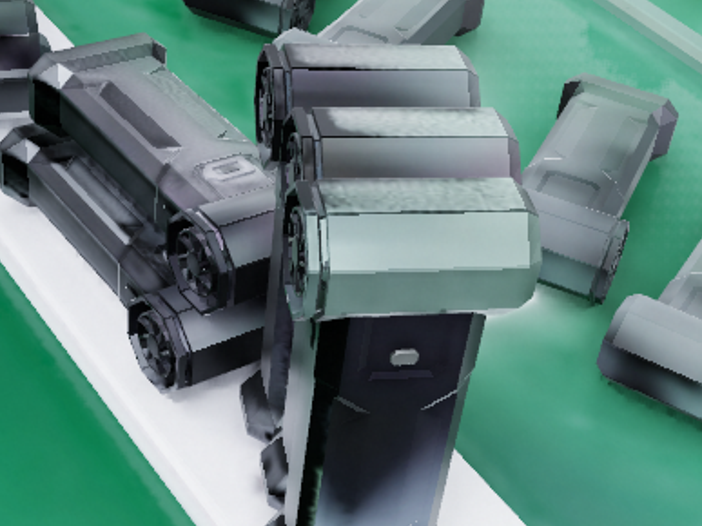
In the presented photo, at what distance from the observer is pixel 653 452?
0.56 m

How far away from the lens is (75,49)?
1.955 ft

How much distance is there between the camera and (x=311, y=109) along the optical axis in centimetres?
42.3

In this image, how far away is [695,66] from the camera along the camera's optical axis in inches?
32.85

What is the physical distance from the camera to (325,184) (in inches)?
15.33

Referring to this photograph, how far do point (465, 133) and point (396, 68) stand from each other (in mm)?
40

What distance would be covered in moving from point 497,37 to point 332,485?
459mm

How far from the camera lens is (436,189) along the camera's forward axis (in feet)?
1.29

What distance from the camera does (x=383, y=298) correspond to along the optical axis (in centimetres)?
38.6

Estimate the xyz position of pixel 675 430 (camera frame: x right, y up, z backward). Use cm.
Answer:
(13.6, -7.0, -57.7)

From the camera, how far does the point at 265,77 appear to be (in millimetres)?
460

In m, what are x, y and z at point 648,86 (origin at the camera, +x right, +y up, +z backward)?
(0.174, 0.103, -0.813)

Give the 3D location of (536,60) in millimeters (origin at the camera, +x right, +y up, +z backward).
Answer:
(109, 118, -821)

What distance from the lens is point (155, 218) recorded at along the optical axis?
547mm

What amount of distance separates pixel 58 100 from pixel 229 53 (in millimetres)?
207
